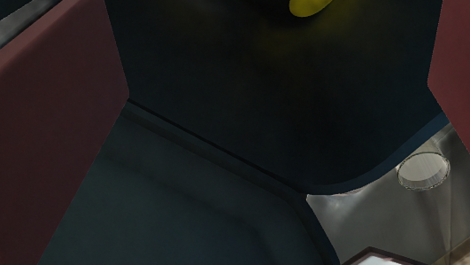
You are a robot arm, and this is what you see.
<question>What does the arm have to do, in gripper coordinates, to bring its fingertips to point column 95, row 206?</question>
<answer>6.0 cm to the left, 7.3 cm down, 2.3 cm forward</answer>
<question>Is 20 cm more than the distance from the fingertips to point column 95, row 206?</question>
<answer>Yep</answer>
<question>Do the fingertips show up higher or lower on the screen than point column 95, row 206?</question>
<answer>Higher</answer>
